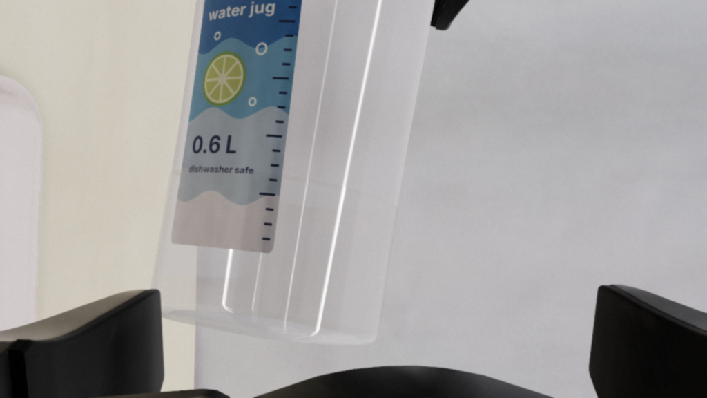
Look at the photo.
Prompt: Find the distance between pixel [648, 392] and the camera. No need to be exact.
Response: 14 centimetres

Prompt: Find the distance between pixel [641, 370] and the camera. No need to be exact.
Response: 14 centimetres

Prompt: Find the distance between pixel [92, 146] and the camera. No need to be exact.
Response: 49 centimetres

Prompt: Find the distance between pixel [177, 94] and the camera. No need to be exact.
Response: 60 centimetres

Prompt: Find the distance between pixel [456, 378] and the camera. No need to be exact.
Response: 8 centimetres

